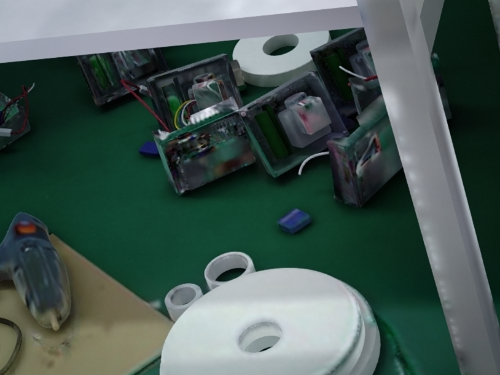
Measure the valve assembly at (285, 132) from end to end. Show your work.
Actual size ≈ 9.6 cm
Edge pixels: (256, 148), (334, 106)
Size in the image = √((334 − 256)² + (148 − 106)²) = 89 px
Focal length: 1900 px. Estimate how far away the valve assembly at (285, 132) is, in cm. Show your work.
Depth = focal length × actual size ÷ size in the image = 1900 × 9.6 ÷ 89 = 204.9 cm
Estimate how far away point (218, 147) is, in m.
1.973
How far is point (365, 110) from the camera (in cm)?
188.6
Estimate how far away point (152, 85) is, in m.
2.052
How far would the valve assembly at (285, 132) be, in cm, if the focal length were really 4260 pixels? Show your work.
Depth = focal length × actual size ÷ size in the image = 4260 × 9.6 ÷ 89 = 459.5 cm
